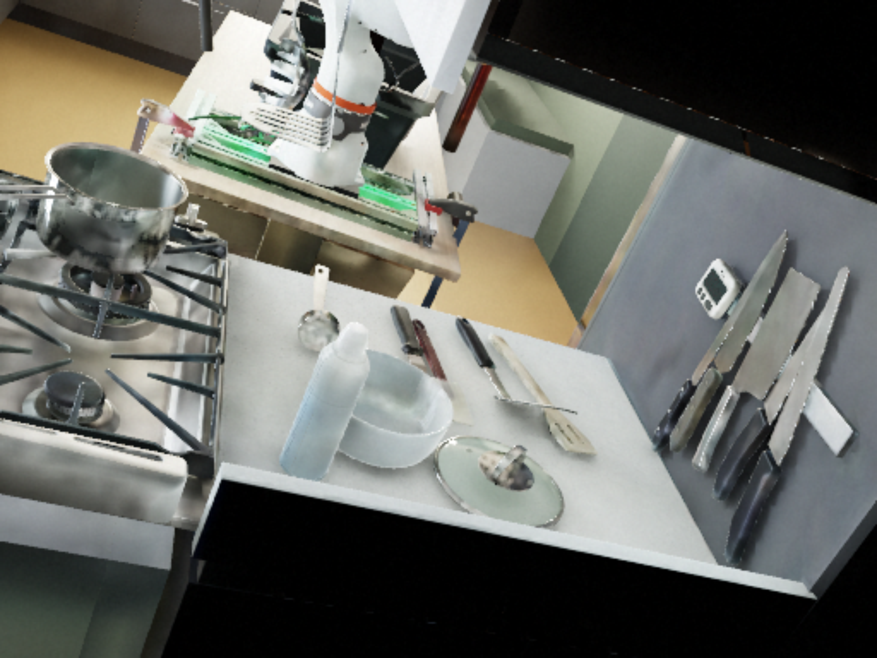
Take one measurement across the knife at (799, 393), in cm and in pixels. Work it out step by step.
True span ≈ 34.8 cm
Edges: (728, 560), (840, 300)
Span in the image = √((840 - 728)² + (560 - 300)²) = 283 px
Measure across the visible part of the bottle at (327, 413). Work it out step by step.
True span ≈ 5.4 cm
Edges: (301, 403), (347, 421)
Span in the image = √((347 - 301)² + (421 - 403)²) = 49 px
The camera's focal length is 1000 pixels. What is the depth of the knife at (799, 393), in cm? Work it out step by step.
Depth = focal length · true span / span in the image = 1000 · 34.8 / 283 = 123.0 cm
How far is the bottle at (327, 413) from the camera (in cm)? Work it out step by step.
Depth = focal length · true span / span in the image = 1000 · 5.4 / 49 = 110.2 cm
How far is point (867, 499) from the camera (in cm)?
108.4
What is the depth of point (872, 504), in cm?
107.6
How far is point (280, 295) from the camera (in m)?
1.46
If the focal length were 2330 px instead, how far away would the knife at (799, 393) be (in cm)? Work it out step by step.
Depth = focal length · true span / span in the image = 2330 · 34.8 / 283 = 286.5 cm
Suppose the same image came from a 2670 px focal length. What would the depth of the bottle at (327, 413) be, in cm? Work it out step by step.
Depth = focal length · true span / span in the image = 2670 · 5.4 / 49 = 294.2 cm
